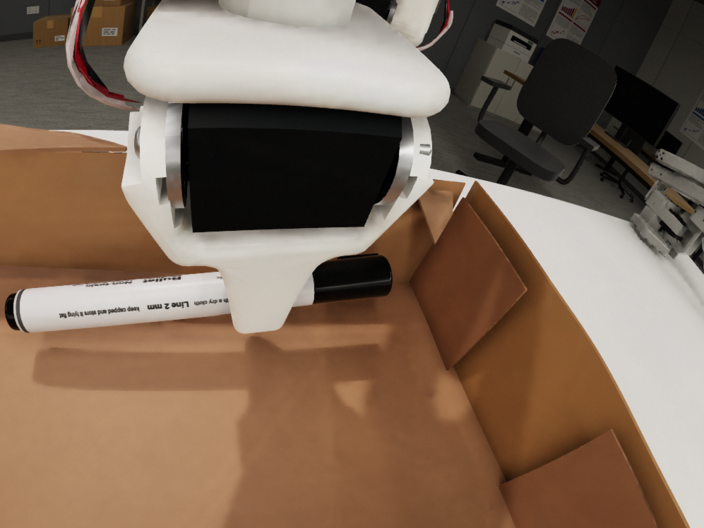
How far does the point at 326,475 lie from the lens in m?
0.114

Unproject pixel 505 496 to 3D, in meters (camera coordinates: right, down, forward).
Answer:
(0.063, 0.096, 0.122)

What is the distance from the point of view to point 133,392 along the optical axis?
4.40 inches

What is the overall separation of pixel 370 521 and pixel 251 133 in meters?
0.124

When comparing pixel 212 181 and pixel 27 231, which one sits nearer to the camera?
pixel 212 181

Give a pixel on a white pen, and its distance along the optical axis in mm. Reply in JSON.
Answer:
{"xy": [49, 310], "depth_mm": 92}

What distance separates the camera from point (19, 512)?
2.48 inches

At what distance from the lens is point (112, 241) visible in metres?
0.134

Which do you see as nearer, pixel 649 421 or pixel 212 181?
pixel 212 181

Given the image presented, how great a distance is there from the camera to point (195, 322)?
14.3 cm

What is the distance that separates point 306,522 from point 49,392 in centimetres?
10.4

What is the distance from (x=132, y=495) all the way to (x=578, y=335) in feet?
0.535

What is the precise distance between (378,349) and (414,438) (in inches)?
1.73

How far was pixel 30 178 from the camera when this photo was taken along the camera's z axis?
10.0 centimetres

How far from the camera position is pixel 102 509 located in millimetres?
79

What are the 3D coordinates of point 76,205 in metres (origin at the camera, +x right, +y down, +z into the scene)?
(-0.110, -0.023, 0.116)

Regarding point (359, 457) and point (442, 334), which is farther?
point (442, 334)

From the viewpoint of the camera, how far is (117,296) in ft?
0.335
